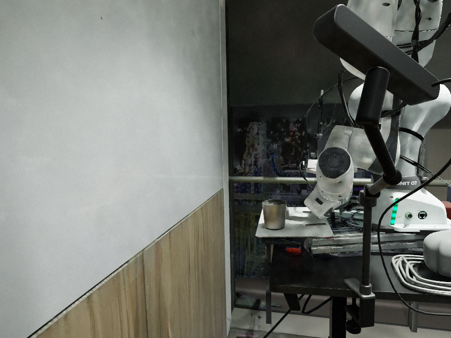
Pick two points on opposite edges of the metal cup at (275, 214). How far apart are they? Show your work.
Actual span ~ 6.1 cm
Endpoints: (263, 214), (285, 214)
Apparent span = 285 - 263 = 22 px
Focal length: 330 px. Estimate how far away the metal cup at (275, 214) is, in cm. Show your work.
Depth = focal length * actual span / apparent span = 330 * 6.1 / 22 = 91.5 cm
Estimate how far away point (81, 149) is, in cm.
65.7
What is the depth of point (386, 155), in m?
0.376
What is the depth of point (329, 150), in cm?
75.0
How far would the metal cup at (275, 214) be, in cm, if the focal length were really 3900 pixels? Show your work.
Depth = focal length * actual span / apparent span = 3900 * 6.1 / 22 = 1081.4 cm
